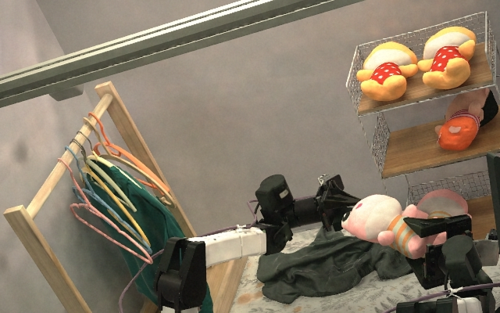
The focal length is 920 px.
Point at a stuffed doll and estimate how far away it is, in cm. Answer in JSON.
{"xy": [451, 137], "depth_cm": 198.1}
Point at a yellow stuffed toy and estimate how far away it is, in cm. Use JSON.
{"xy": [394, 62], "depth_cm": 198.5}
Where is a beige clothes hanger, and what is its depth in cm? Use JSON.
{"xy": [116, 158], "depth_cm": 212.5}
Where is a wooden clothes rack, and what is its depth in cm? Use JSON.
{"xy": [52, 269], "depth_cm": 186.2}
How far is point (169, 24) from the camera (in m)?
1.029
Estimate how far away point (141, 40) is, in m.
1.023
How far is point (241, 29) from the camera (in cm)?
98.8
